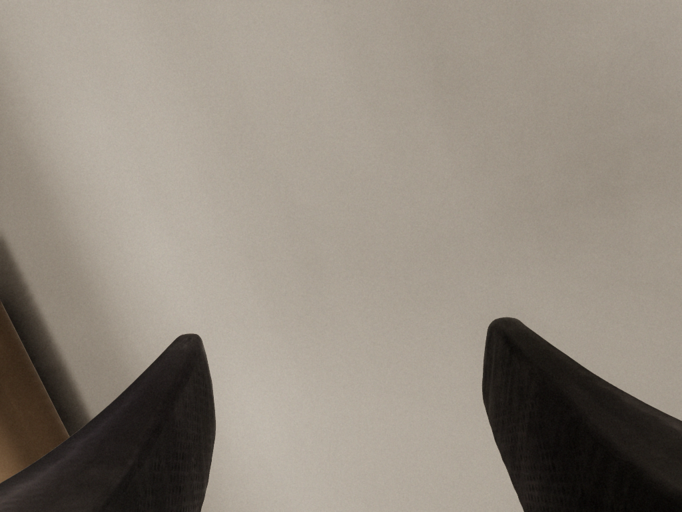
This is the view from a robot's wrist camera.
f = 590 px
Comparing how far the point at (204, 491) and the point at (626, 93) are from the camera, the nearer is the point at (204, 491).
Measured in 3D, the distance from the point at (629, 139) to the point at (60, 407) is 210 millimetres.
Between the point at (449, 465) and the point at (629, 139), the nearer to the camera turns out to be the point at (629, 139).
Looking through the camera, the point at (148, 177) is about 180 millimetres away.
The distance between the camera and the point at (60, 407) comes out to 200 millimetres.
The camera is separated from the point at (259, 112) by 179 millimetres.
